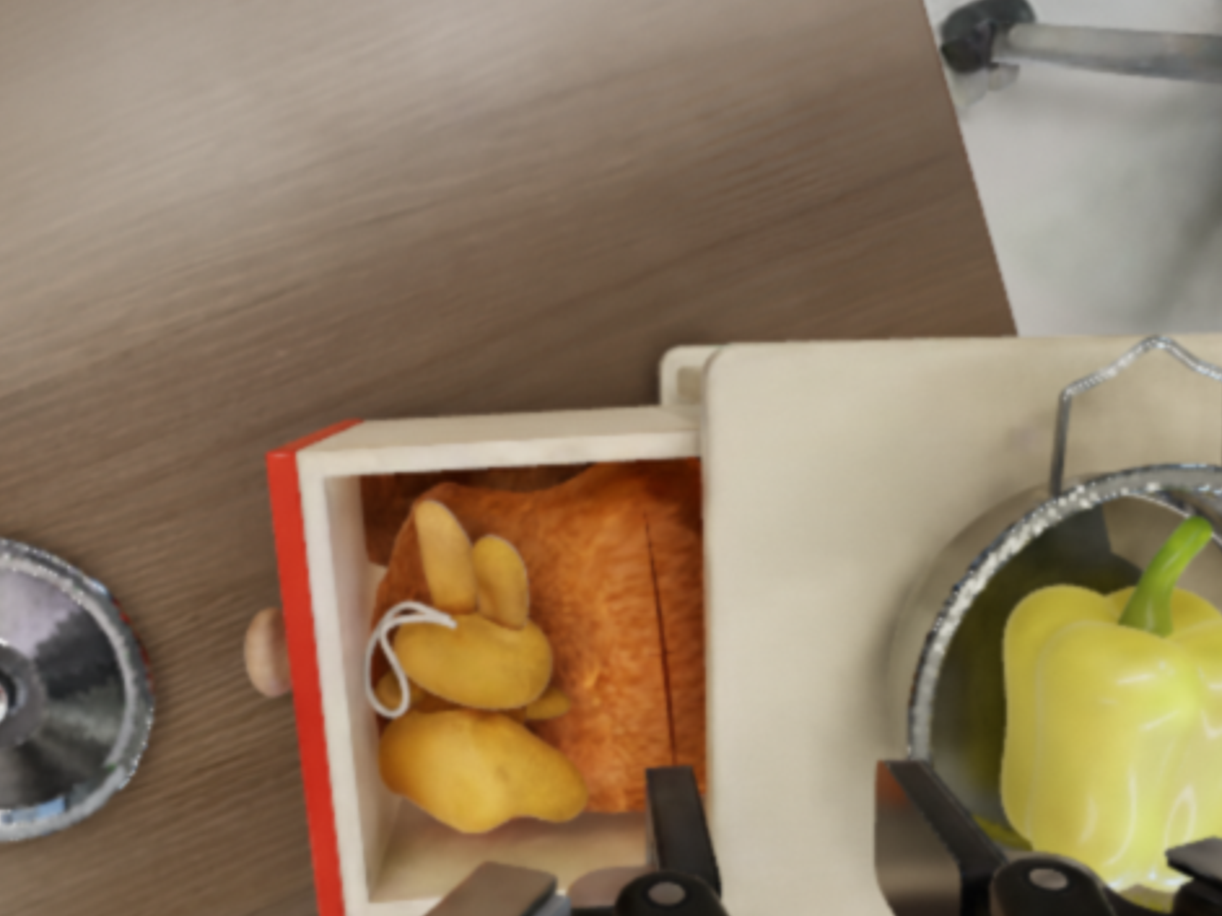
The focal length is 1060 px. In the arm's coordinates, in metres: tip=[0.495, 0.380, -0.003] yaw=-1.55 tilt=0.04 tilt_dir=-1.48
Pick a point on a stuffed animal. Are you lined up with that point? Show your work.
Stuffed animal: at (486, 696)
Where the gripper would land: (711, 683)
Offset right in the image ~ -0.050 m
Offset up in the image ~ -0.007 m
Image right, in the arm's axes = (cos(yaw), sin(yaw)) = (cos(-1.55), sin(-1.55)) = (0.021, -1.000)
Image up, in the arm's axes = (-sin(yaw), cos(yaw)) = (1.000, 0.021)
Move = offset right * image right + offset up * image up = -0.050 * (0.021, -1.000) + (-0.007) * (1.000, 0.021) = (-0.008, 0.050) m
Target = tip + move = (0.495, 0.380) + (-0.008, 0.050) = (0.487, 0.430) m
Length of the move = sqrt((-0.008)**2 + 0.050**2) = 0.051 m
Lined up (within 0.02 m)? 0.051 >= 0.02, so no
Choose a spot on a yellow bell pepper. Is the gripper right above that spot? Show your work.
Yellow bell pepper: at (1140, 766)
Where the gripper would land: (711, 683)
Offset right in the image ~ 0.073 m
Offset up in the image ~ -0.005 m
Image right, in the arm's axes = (cos(yaw), sin(yaw)) = (cos(-1.55), sin(-1.55)) = (0.021, -1.000)
Image up, in the arm's axes = (-sin(yaw), cos(yaw)) = (1.000, 0.021)
Move = offset right * image right + offset up * image up = 0.073 * (0.021, -1.000) + (-0.005) * (1.000, 0.021) = (-0.003, -0.073) m
Target = tip + move = (0.495, 0.380) + (-0.003, -0.073) = (0.492, 0.307) m
Length of the move = sqrt((-0.003)**2 + (-0.073)**2) = 0.073 m
Lined up (within 0.02 m)? 0.073 >= 0.02, so no
